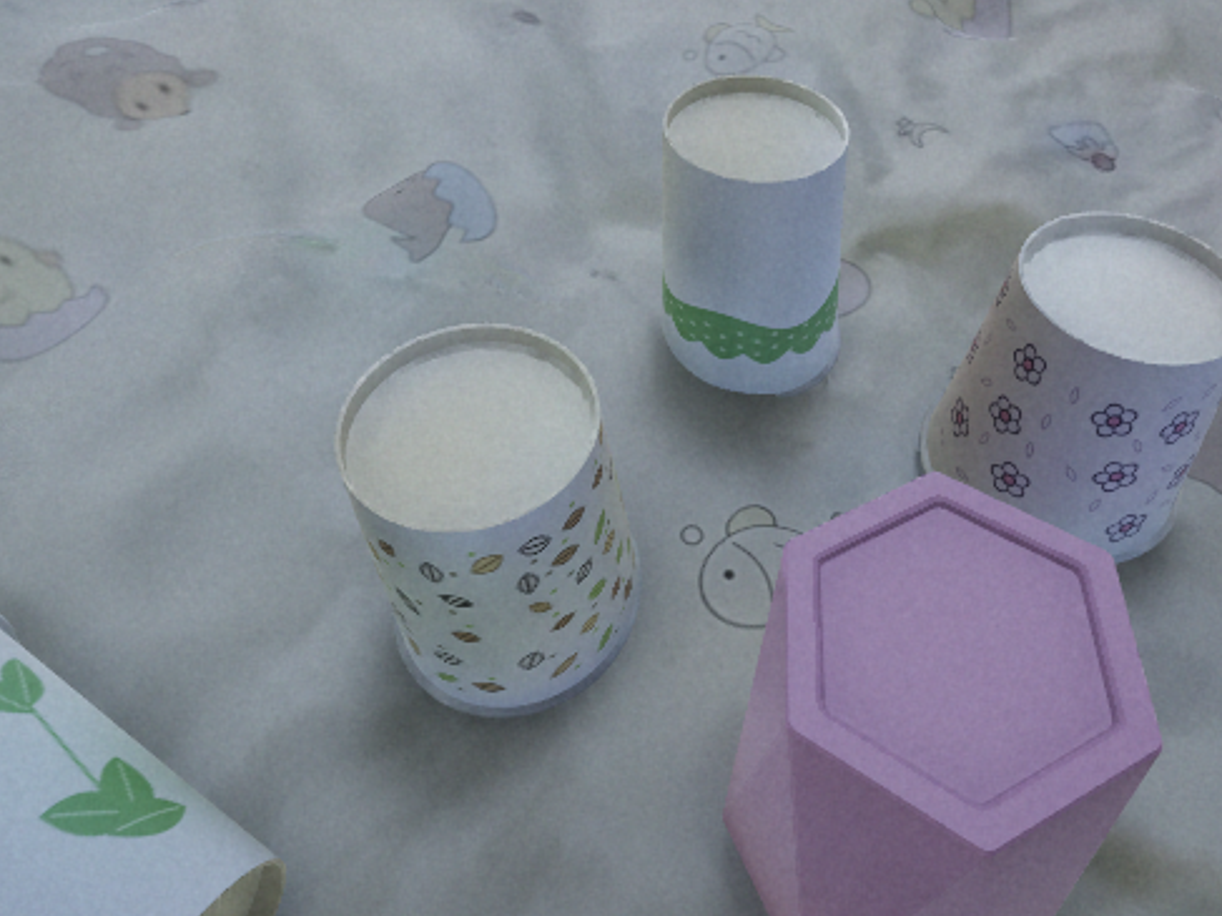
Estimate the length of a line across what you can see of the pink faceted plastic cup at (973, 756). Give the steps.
True size ≈ 5.8 cm
Edge pixels: (747, 704), (1134, 793)
Size in pixels = √((1134 − 747)² + (793 − 704)²) = 397 px
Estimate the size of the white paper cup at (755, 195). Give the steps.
True size ≈ 9.4 cm
Edge pixels: (755, 75), (755, 394)
Size in pixels = 394 − 75 = 319 px
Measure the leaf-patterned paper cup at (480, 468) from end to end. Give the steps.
True size ≈ 9.3 cm
Edge pixels: (435, 331), (559, 704)
Size in pixels = √((559 − 435)² + (704 − 331)²) = 393 px
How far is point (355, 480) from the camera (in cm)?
18.2
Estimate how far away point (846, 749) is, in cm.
11.6
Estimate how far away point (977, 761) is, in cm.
11.6
